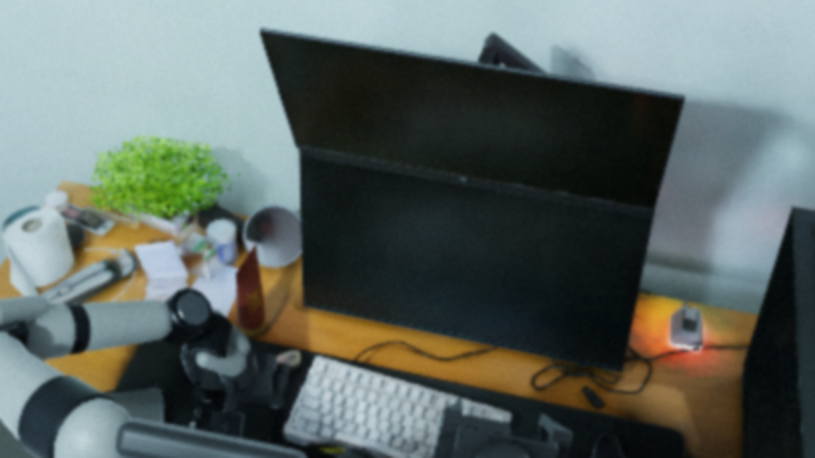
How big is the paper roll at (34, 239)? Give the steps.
Real span ≈ 13.6 cm
Edge pixels: (27, 208), (45, 283)
Span in the image = √((45 − 27)² + (283 − 208)²) = 77 px
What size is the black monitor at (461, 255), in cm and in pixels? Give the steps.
Real span ≈ 52.8 cm
Edge pixels: (300, 223), (638, 290)
Span in the image = √((638 − 300)² + (290 − 223)²) = 345 px
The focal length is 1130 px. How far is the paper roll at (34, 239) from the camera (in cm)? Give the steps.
Depth = focal length × real span / span in the image = 1130 × 13.6 / 77 = 199.6 cm
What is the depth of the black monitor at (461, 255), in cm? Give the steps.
Depth = focal length × real span / span in the image = 1130 × 52.8 / 345 = 172.9 cm
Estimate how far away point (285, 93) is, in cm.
157.4
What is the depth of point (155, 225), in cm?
206.1
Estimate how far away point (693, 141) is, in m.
1.80
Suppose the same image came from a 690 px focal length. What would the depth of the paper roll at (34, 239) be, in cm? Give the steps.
Depth = focal length × real span / span in the image = 690 × 13.6 / 77 = 121.9 cm
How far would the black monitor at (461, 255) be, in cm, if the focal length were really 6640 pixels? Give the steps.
Depth = focal length × real span / span in the image = 6640 × 52.8 / 345 = 1016.2 cm
